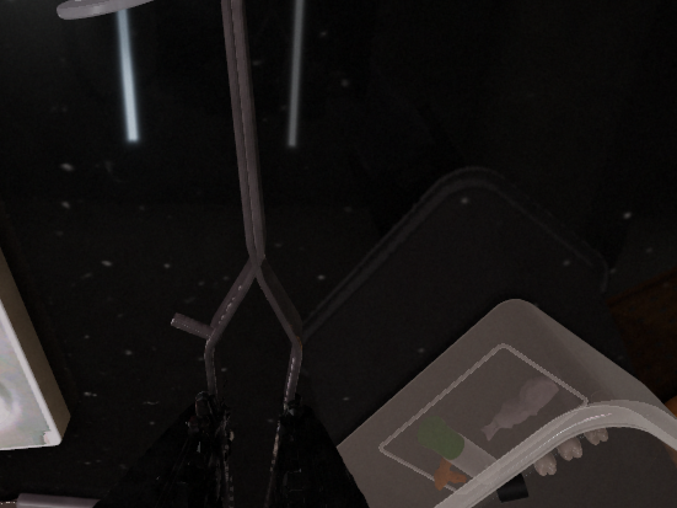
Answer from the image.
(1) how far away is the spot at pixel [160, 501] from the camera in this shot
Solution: 6.1cm.
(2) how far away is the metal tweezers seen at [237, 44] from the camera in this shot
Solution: 6.5cm.
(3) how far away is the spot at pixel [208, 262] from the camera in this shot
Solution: 16.9cm.
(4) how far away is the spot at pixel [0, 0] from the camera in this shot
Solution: 13.1cm.
